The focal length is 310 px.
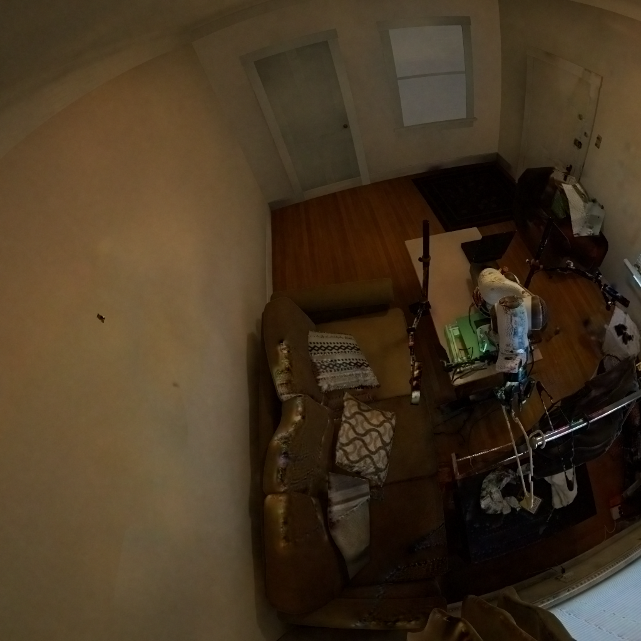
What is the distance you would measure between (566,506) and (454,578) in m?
0.93

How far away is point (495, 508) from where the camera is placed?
1381 mm

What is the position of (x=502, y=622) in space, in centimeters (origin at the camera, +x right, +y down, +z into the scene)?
(65.1, 107.8, 60.9)

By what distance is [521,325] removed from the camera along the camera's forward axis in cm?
70.1

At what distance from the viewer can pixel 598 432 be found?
0.74 metres

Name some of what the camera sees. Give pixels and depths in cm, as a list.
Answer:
- metal clothes rack (504, 457): 94.4 cm
- crumpled cloth (499, 504): 138.2 cm
- fringed white pillow (340, 353): 201.7 cm
- white clothes hanger (529, 499): 69.7 cm
- laptop (482, 252): 190.6 cm
- striped pillow (347, 505): 150.5 cm

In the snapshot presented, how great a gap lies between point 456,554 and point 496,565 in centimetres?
33.4

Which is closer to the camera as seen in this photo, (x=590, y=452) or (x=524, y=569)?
(x=590, y=452)

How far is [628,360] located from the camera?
76.9cm

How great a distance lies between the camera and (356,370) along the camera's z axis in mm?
1966

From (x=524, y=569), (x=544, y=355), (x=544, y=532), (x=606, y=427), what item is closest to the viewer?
(x=606, y=427)

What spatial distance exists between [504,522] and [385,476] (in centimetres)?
80.7

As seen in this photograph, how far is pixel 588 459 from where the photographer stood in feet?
2.48

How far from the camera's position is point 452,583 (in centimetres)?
153.7

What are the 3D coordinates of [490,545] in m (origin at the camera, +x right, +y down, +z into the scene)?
(0.989, 1.309, 1.314)

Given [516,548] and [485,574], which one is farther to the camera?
[485,574]

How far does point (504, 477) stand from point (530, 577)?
3.443 ft

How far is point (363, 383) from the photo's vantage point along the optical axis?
1.94m
